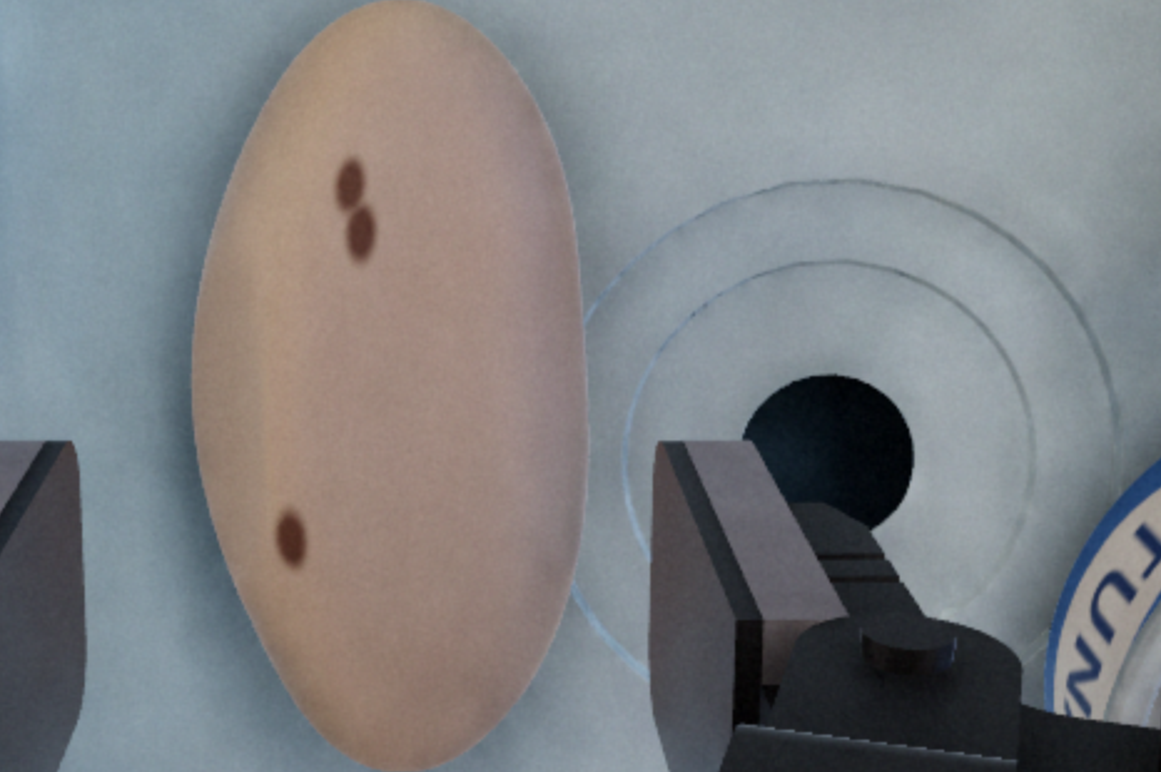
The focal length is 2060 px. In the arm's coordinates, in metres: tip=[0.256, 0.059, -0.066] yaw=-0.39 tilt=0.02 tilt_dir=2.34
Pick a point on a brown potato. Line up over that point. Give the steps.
Brown potato: at (449, 315)
Spot straight below the gripper: (380, 462)
Gap right in the image ≈ 0.007 m
Gap up in the image ≈ 0.013 m
Image right, in the arm's axes = (cos(yaw), sin(yaw)) = (cos(-0.39), sin(-0.39)) = (0.925, -0.380)
Image up, in the arm's axes = (-sin(yaw), cos(yaw)) = (0.380, 0.925)
Move = gap right * image right + gap up * image up = 0.007 * (0.925, -0.380) + 0.013 * (0.380, 0.925) = (0.011, 0.009) m
Target = tip + move = (0.256, 0.059) + (0.011, 0.009) = (0.267, 0.068) m
Distance to move = sqrt(0.011^2 + 0.009^2) = 0.014 m
Lined up before the move (within 0.02 m)? 0.014 < 0.02, so yes
